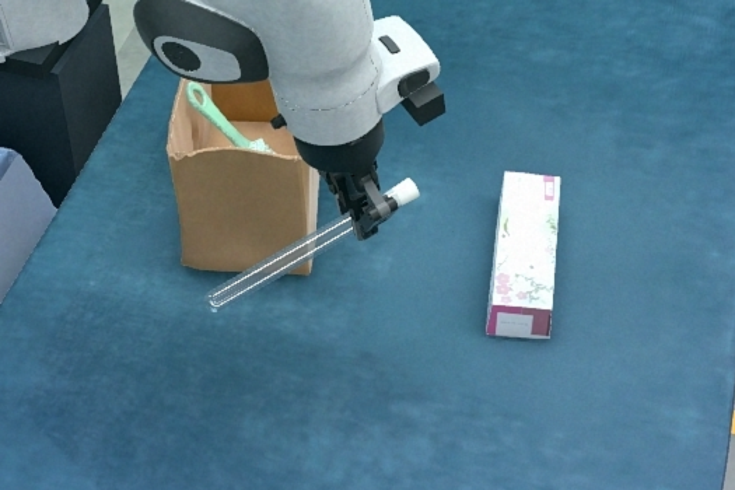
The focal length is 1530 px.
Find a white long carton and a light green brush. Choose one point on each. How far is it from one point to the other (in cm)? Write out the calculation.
White long carton: pixel (529, 262), depth ≈ 150.4 cm
Light green brush: pixel (234, 139), depth ≈ 154.9 cm
Gap across the image ≈ 32.2 cm
Depth gap = 154.9 - 150.4 = 4.5 cm
Total distance = sqrt(gap across the image^2 + depth gap^2) = sqrt(32.2^2 + 4.5^2) = 32.5 cm
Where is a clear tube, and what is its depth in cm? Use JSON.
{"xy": [220, 293], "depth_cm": 132.5}
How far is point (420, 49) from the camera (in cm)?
122.2
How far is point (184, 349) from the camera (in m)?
1.464
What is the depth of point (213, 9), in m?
1.109
